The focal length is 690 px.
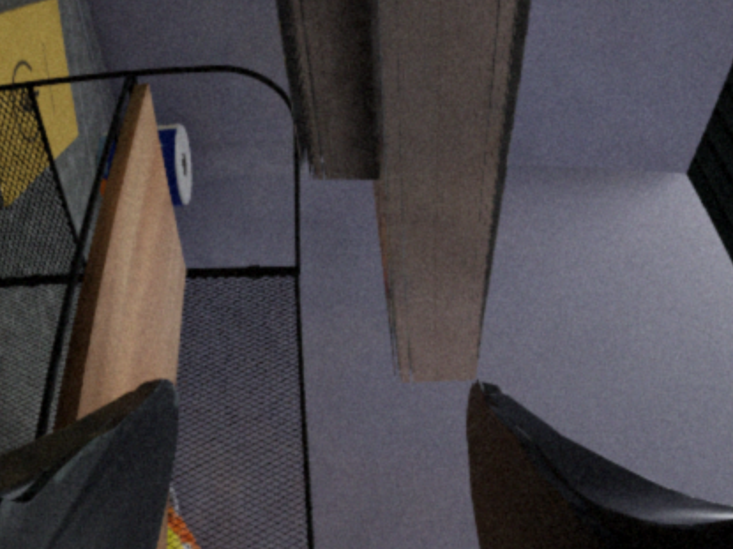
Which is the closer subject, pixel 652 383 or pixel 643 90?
pixel 652 383

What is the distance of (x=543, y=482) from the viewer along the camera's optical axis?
0.089 metres

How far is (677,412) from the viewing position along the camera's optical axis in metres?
0.758

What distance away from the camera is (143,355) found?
12.75 inches

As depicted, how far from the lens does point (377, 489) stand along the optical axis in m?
0.688

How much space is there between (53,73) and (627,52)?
0.713 meters

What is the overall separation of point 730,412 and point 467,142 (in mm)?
785

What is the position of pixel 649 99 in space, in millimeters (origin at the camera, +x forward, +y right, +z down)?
(930, 409, -260)

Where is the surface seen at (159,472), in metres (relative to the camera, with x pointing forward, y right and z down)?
(0.129, -0.041, 0.039)

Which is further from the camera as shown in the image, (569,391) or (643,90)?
(643,90)

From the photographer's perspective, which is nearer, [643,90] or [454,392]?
[454,392]

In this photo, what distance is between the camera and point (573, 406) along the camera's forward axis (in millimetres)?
759

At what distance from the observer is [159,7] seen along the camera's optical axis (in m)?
0.788

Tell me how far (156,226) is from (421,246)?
0.833 feet

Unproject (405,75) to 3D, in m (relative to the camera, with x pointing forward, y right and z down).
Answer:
(0.117, 0.007, -0.035)

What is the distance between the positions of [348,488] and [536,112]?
58.2 cm

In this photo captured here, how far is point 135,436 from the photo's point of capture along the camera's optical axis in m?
0.116

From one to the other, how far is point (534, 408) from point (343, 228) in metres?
0.345

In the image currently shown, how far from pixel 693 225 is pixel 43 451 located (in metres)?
1.032

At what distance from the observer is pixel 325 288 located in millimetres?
850

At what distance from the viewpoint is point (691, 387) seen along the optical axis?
781 millimetres
